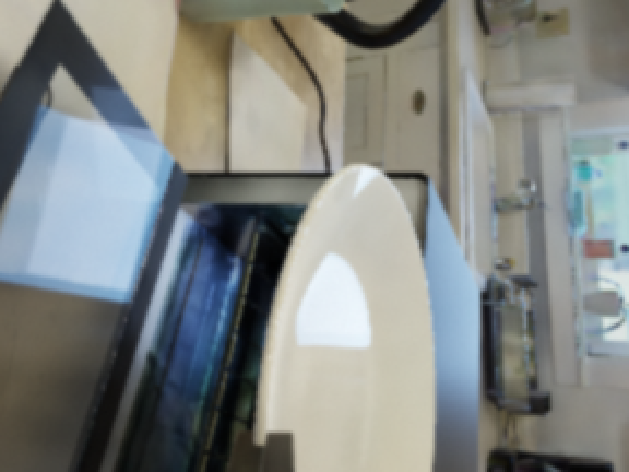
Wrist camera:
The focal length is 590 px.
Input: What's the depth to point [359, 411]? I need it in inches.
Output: Roughly 9.7 in from the viewpoint.
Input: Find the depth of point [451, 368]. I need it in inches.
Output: 16.0 in from the camera.
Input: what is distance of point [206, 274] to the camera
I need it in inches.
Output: Its depth is about 17.8 in.
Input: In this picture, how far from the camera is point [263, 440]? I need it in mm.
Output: Point [263, 440] sits about 142 mm away.
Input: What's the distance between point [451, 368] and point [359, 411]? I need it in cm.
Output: I'd say 17.7 cm.
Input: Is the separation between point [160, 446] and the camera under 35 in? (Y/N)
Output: Y
